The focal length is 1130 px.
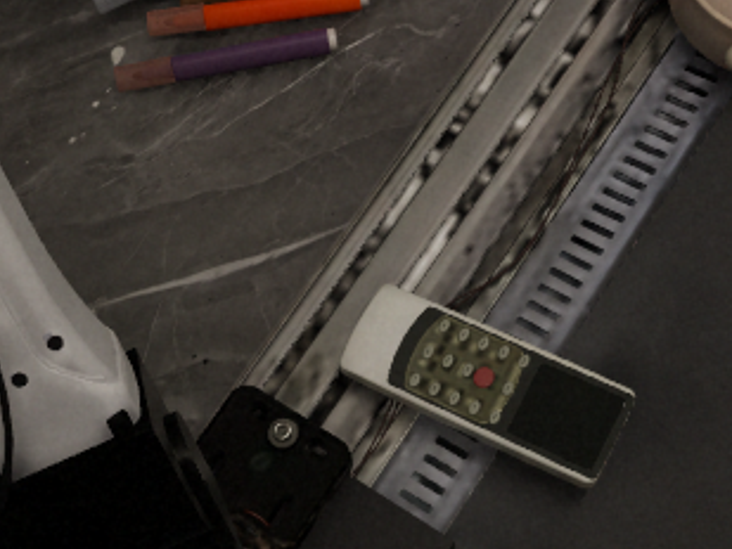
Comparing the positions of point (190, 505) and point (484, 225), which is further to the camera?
point (484, 225)

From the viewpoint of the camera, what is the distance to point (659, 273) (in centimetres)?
60.7

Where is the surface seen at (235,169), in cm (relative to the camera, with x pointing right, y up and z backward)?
(-7.5, 6.1, -65.3)

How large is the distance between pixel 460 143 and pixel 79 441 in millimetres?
319

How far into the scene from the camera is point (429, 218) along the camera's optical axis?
0.625 metres

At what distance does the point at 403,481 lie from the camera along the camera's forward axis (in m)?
0.566

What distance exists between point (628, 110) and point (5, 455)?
1.322ft

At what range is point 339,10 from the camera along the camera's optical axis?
683 millimetres

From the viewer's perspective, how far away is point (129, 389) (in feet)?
1.332

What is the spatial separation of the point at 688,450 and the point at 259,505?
0.690 feet

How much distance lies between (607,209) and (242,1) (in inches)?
9.70

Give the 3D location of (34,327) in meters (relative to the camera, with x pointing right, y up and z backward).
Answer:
(-0.114, -0.018, -0.378)

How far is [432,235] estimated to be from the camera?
2.040ft

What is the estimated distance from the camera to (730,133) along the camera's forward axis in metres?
0.638

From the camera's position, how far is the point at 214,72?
26.51 inches

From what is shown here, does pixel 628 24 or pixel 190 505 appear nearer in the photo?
pixel 190 505

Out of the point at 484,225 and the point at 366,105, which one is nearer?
the point at 484,225

